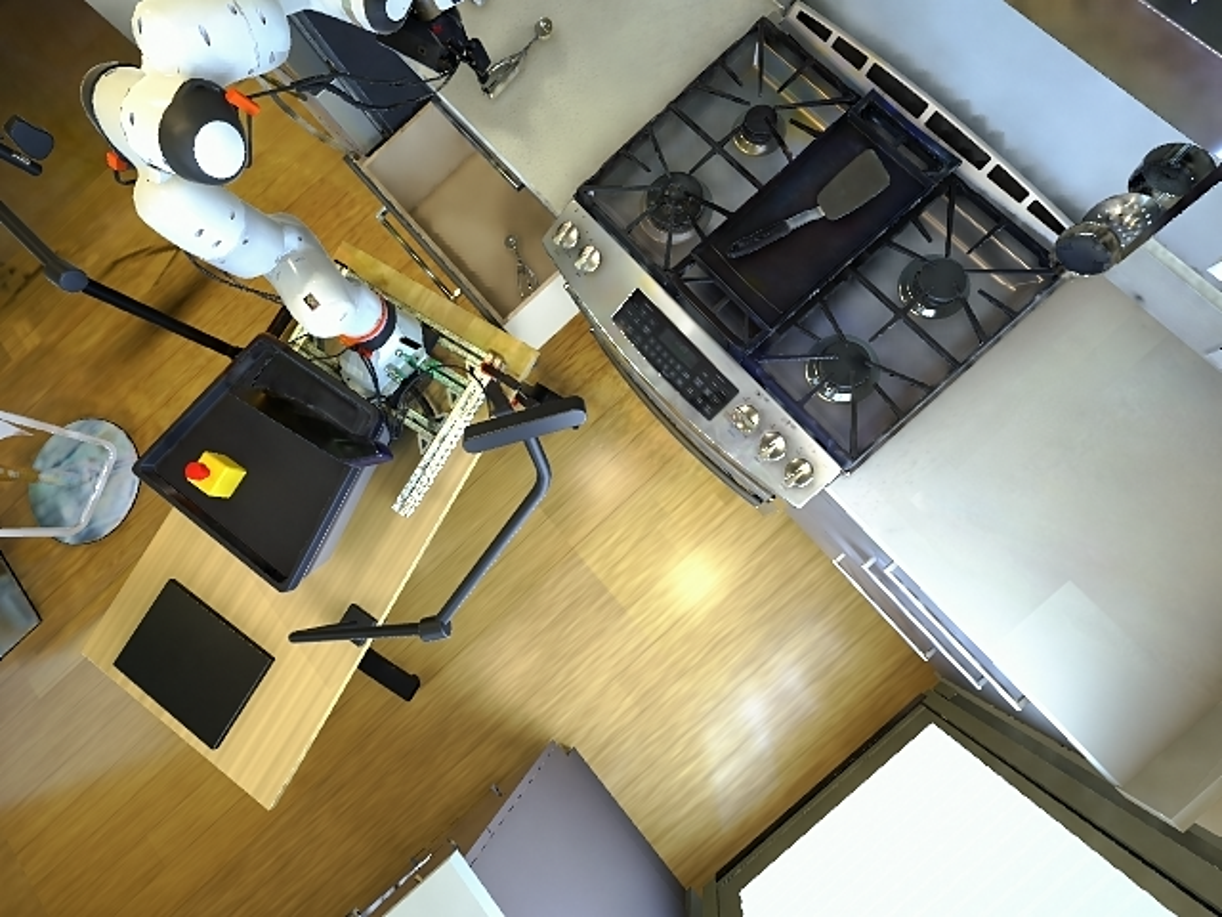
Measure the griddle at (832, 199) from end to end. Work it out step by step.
Real size ≈ 53.0 cm
Edge pixels: (702, 316), (916, 126)
Apparent size = √((916 − 702)² + (316 − 126)²) = 286 px
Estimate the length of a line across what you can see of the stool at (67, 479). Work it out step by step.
Real size ≈ 47.4 cm
Edge pixels: (63, 542), (72, 422)
Apparent size = √((72 − 63)² + (542 − 422)²) = 120 px
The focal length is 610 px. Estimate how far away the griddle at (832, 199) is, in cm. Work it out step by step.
Distance from the camera = focal length × real size ÷ apparent size = 610 × 53.0 ÷ 286 = 113.0 cm
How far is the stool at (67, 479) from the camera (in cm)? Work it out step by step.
Distance from the camera = focal length × real size ÷ apparent size = 610 × 47.4 ÷ 120 = 240.9 cm
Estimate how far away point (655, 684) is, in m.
2.00
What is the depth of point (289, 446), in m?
1.30
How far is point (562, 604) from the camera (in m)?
2.07
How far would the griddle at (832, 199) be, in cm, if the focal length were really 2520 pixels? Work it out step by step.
Distance from the camera = focal length × real size ÷ apparent size = 2520 × 53.0 ÷ 286 = 467.0 cm
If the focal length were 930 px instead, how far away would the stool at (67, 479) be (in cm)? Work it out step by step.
Distance from the camera = focal length × real size ÷ apparent size = 930 × 47.4 ÷ 120 = 367.4 cm
